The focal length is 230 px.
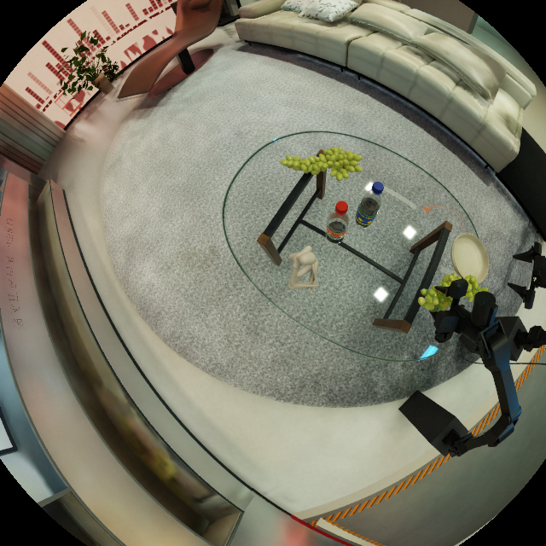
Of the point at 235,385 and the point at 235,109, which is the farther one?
the point at 235,109

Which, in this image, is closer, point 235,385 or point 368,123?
point 235,385

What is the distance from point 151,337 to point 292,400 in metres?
0.881

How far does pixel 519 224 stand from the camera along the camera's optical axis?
2.968 feet

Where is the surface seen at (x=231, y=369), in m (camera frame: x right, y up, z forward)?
(-0.212, -0.496, 1.080)

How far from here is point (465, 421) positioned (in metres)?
0.796

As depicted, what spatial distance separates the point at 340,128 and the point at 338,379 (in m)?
1.481

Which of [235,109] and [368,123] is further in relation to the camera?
[235,109]

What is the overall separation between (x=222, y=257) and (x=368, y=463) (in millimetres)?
1429

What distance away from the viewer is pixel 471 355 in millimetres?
869

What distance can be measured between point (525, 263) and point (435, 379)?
3.560 feet

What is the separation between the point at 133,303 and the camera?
1.250 m

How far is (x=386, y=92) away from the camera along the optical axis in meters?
1.241

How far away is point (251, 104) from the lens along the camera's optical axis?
138.8cm

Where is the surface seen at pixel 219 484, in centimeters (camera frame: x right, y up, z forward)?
(-28.2, -111.8, 81.2)

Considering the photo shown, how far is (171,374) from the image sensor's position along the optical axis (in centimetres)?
113.6

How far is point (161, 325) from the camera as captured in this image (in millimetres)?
1186

